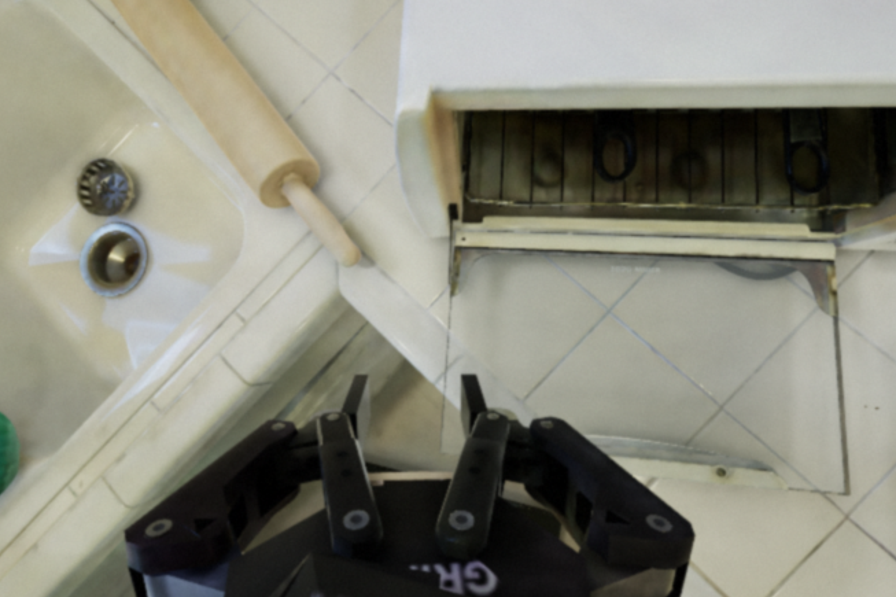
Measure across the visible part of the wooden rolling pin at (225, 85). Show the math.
Physical size ≈ 5.8 cm
Edge pixels: (193, 111), (245, 70)
Apparent size = √((245 − 193)² + (111 − 70)²) = 66 px
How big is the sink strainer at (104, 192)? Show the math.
Physical size ≈ 8.6 cm
Edge pixels: (104, 158), (104, 216)
Apparent size = 216 − 158 = 58 px
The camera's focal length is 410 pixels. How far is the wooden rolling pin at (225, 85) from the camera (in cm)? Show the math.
Depth = focal length × physical size / apparent size = 410 × 5.8 / 66 = 36.0 cm
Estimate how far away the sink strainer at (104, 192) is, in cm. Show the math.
Depth = focal length × physical size / apparent size = 410 × 8.6 / 58 = 60.8 cm
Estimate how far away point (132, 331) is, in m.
0.610
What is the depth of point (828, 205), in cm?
25.8
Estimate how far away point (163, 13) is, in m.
0.354
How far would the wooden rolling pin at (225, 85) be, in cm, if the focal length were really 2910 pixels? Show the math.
Depth = focal length × physical size / apparent size = 2910 × 5.8 / 66 = 255.7 cm
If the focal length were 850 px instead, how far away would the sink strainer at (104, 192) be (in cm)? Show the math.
Depth = focal length × physical size / apparent size = 850 × 8.6 / 58 = 126.0 cm
